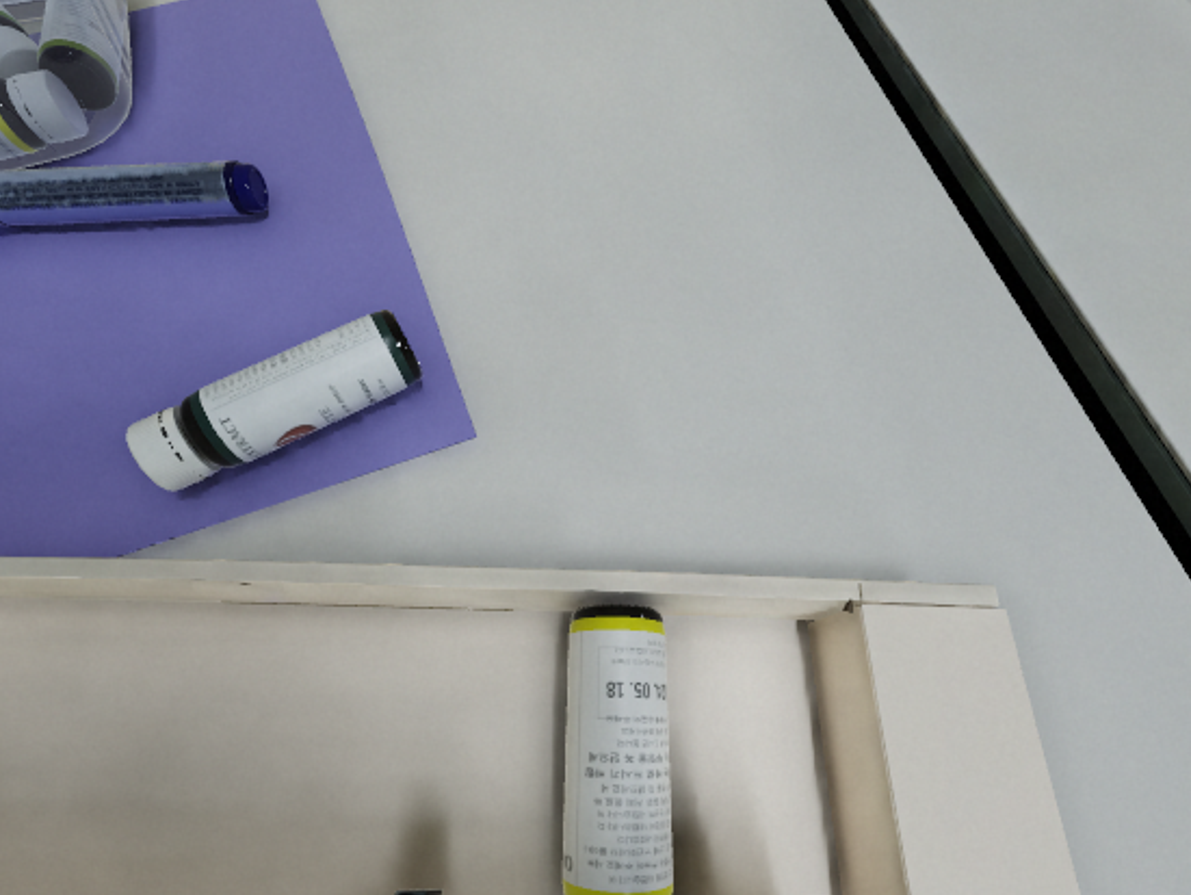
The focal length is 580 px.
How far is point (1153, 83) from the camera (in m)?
0.24
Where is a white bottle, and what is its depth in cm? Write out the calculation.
Position in the image: (607, 763)
Opposite edges: (565, 770), (669, 770)
Size in the image = 669 − 565 = 104 px
Physical size ≈ 2.3 cm
Distance from the camera = focal length × physical size / size in the image = 580 × 2.3 / 104 = 12.8 cm
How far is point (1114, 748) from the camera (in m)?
0.15
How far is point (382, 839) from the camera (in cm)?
13.9
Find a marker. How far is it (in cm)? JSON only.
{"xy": [195, 183], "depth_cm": 19.8}
